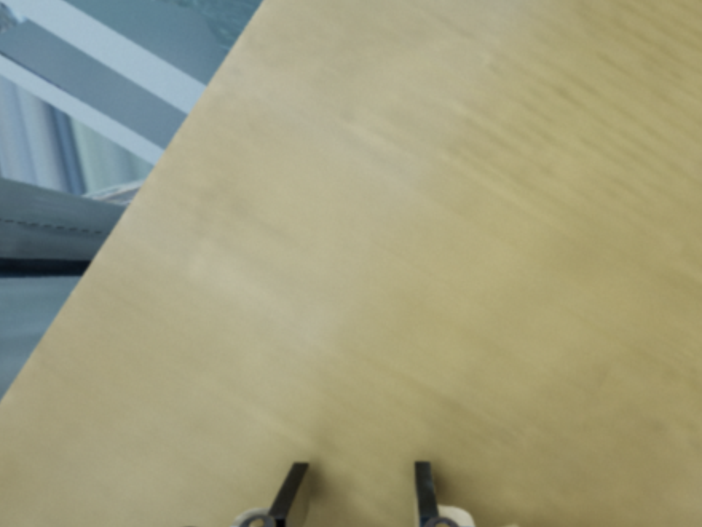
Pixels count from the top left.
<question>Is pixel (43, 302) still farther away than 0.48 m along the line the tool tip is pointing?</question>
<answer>No</answer>
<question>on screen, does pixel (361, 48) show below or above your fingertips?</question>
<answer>Above</answer>
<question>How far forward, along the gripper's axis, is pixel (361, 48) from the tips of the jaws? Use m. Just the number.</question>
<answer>0.006</answer>
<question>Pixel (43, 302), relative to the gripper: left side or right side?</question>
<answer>left</answer>
